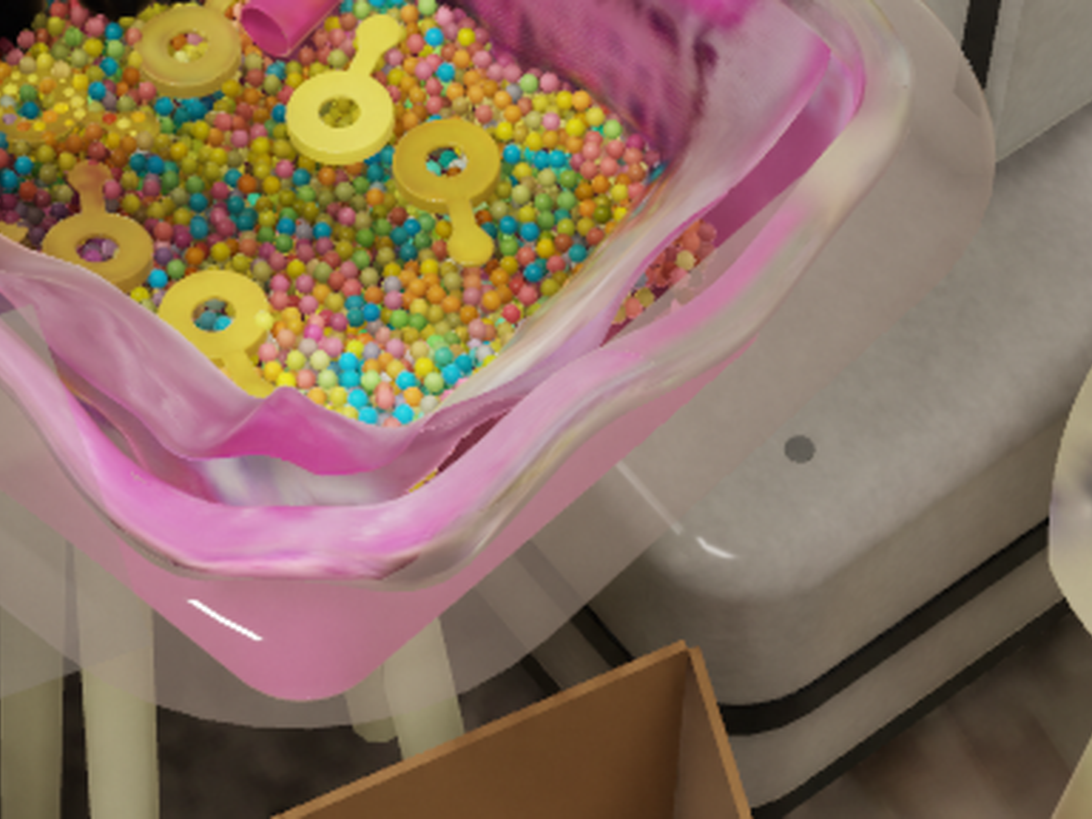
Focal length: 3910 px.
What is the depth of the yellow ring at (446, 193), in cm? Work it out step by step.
Real span ≈ 2.7 cm
Opposite edges: (401, 193), (491, 193)
Span in the image = 491 - 401 = 90 px
Distance from the camera = focal length × real span / span in the image = 3910 × 2.7 / 90 = 117.3 cm
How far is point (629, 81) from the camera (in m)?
1.18
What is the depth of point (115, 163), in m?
1.18
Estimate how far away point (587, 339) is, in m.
1.05
